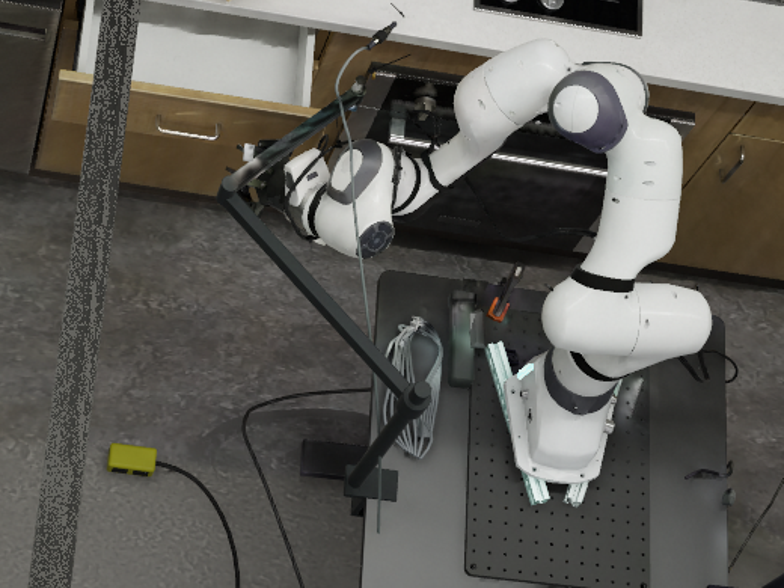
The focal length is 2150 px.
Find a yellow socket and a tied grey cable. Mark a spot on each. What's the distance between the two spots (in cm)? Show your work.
Yellow socket: pixel (128, 460), depth ≈ 408.2 cm
Tied grey cable: pixel (425, 430), depth ≈ 346.1 cm
Difference in the image plane ≈ 54.2 cm
Depth difference = 408.2 − 346.1 = 62.1 cm
Total distance = √(difference in the image plane² + depth difference²) = √(54.2² + 62.1²) = 82.4 cm
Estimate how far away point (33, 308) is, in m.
4.214
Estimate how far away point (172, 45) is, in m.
3.699
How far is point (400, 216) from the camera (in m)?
3.388
